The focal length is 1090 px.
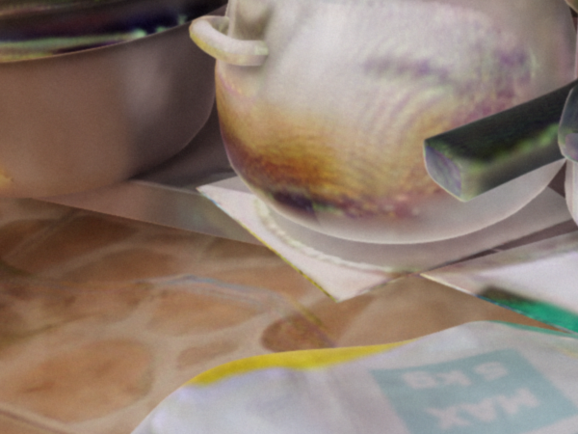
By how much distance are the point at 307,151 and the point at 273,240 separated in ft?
0.320

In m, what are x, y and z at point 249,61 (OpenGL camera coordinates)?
(-0.022, 0.086, -0.605)

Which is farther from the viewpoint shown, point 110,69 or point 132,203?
point 132,203

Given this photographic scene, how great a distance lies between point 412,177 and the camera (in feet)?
1.958

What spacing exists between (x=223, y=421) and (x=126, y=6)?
316 mm

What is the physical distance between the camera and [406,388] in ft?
1.605

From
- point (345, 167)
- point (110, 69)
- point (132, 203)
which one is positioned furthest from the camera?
point (132, 203)

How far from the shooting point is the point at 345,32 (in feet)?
1.903

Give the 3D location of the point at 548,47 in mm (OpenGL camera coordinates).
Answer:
(145, 95, -608)

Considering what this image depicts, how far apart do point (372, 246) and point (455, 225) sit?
64mm

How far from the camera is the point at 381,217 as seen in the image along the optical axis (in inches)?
24.16

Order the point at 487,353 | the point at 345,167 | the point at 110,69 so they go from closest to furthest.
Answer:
the point at 487,353 < the point at 345,167 < the point at 110,69

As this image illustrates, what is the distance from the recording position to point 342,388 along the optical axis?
1.577 feet

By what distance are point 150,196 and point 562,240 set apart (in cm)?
29.8

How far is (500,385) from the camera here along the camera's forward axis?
0.490m

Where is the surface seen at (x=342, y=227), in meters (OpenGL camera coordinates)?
(0.031, -0.006, -0.632)

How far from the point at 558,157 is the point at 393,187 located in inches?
5.36

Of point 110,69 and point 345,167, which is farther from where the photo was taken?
point 110,69

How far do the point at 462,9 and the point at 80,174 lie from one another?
31.0 centimetres

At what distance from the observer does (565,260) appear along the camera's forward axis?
63.2 cm

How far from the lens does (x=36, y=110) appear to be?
0.717 metres

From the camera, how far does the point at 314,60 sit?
1.934 ft
